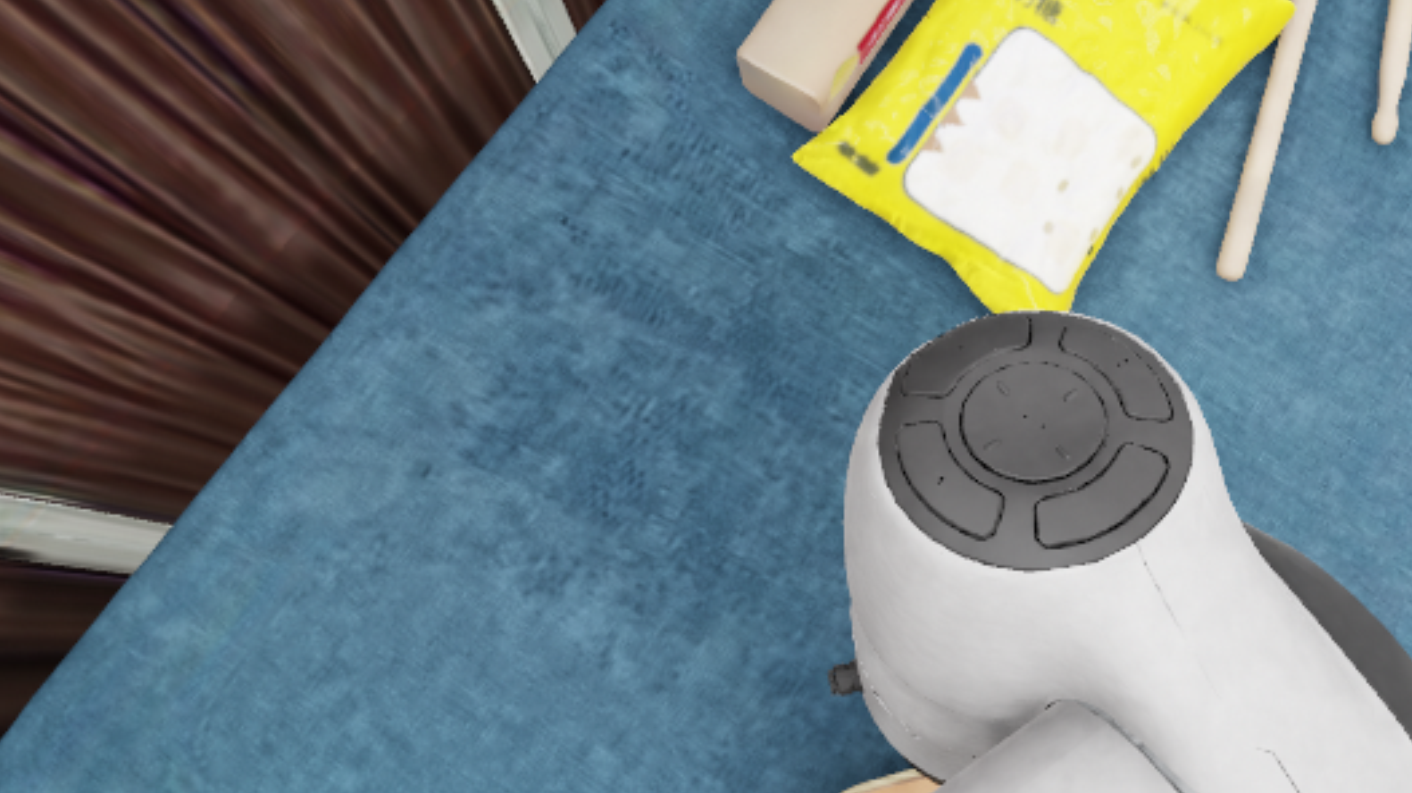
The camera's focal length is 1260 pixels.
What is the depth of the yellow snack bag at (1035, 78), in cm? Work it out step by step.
Physical span ≈ 15.0 cm
Endpoints: (932, 3), (1157, 167)
Span in pixels = √((1157 − 932)² + (167 − 3)²) = 278 px
Depth = focal length × physical span ÷ span in pixels = 1260 × 15.0 ÷ 278 = 68.0 cm
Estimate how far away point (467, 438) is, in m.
0.650
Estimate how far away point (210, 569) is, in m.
0.628
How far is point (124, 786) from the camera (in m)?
0.603
